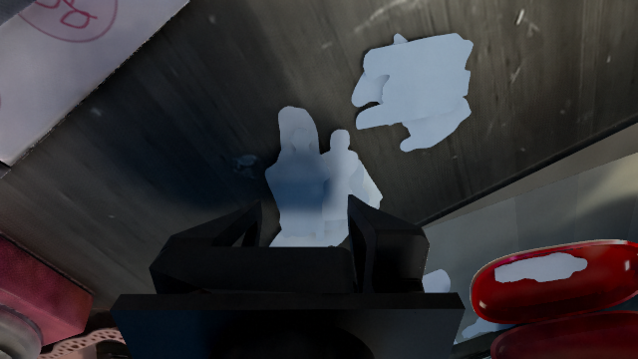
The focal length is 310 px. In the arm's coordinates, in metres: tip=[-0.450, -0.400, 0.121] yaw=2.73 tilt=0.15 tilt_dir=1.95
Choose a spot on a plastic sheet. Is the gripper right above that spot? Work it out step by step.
Plastic sheet: at (550, 174)
Where the gripper would land: (302, 183)
Error right in the image: about 0.193 m
Error up in the image: about -0.010 m (measured parallel to the ground, though from here the point appears above the landing spot)
Image right, in the arm's axes = (cos(yaw), sin(yaw)) = (cos(2.73), sin(2.73)) = (-0.916, 0.400)
Image up, in the arm's axes = (-sin(yaw), cos(yaw)) = (-0.400, -0.916)
Move = error right * image right + error up * image up = 0.193 * (-0.916, 0.400) + (-0.010) * (-0.400, -0.916) = (-0.173, 0.086) m
Target = tip + move = (-0.450, -0.400) + (-0.173, 0.086) = (-0.623, -0.314) m
Distance to move = sqrt((-0.173)^2 + 0.086^2) = 0.193 m
Lined up (within 0.02 m)? 0.193 >= 0.02, so no
